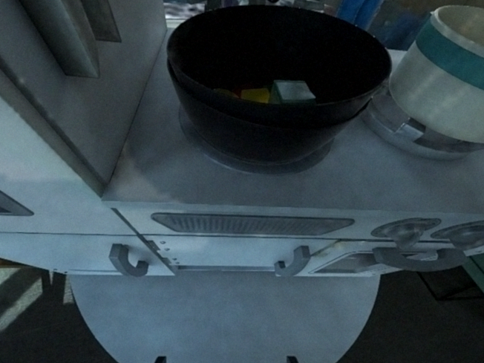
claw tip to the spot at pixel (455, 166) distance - 278 mm
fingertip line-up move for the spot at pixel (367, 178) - 126 mm to the right, then 143 mm up
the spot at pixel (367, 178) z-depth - 177 mm
